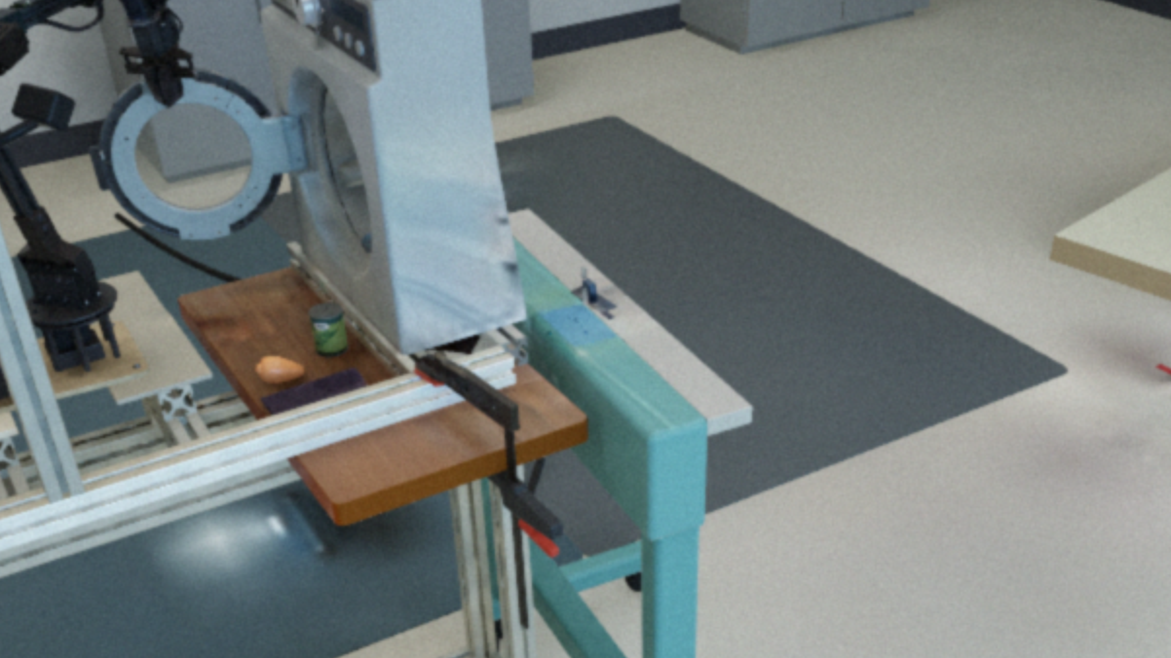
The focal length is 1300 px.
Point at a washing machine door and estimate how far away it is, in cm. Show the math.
Position in the image: (205, 193)
Endpoints: (123, 93), (260, 214)
Size in pixels = sqrt((260 - 123)**2 + (214 - 93)**2) = 183 px
Real size ~ 22.9 cm
Distance from the camera = focal length * real size / size in pixels = 1300 * 22.9 / 183 = 162.7 cm
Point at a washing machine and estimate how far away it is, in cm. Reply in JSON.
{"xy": [429, 261], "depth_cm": 156.0}
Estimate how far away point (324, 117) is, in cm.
170.4
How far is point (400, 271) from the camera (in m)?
1.546
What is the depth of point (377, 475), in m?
1.471
